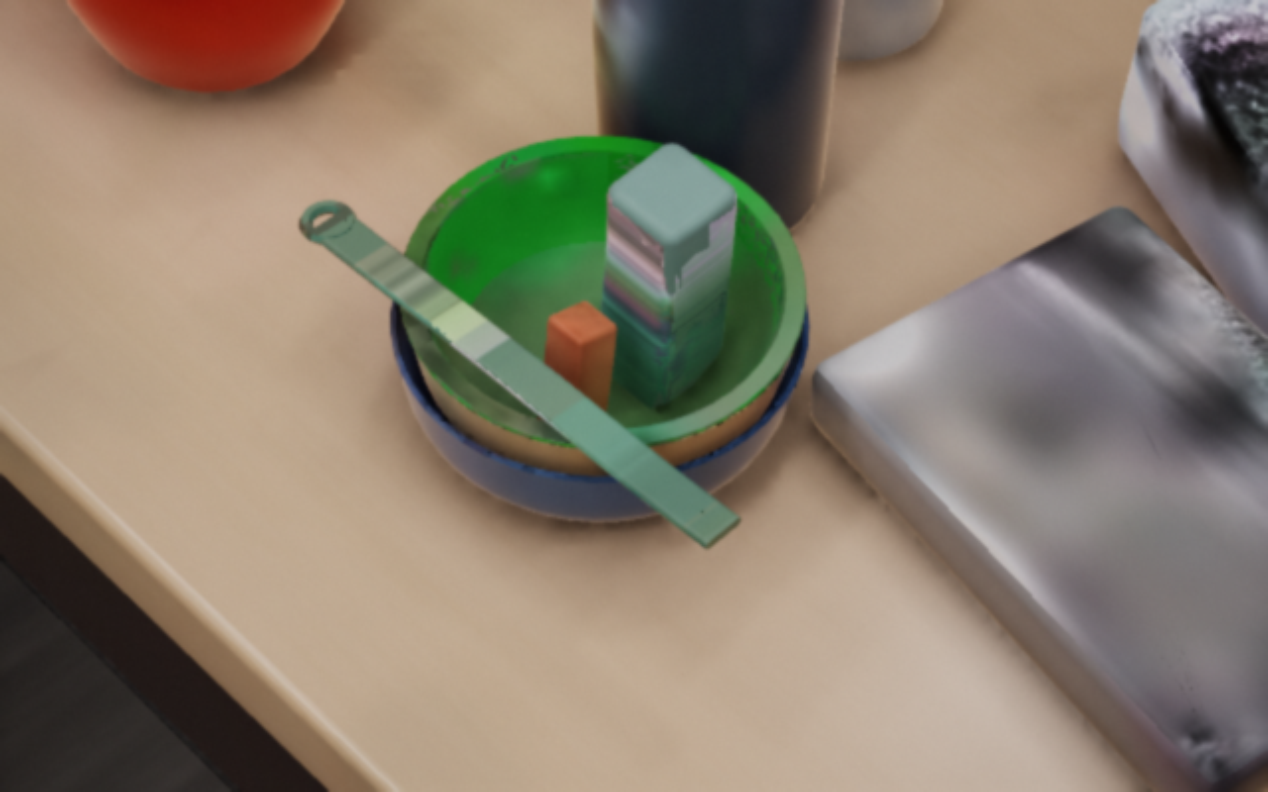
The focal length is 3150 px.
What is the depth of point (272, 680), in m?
1.081
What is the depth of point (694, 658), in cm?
109.0
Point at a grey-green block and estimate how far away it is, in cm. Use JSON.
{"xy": [662, 325], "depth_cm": 110.2}
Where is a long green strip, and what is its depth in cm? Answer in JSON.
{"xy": [575, 422], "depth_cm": 106.7}
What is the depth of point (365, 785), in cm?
106.3
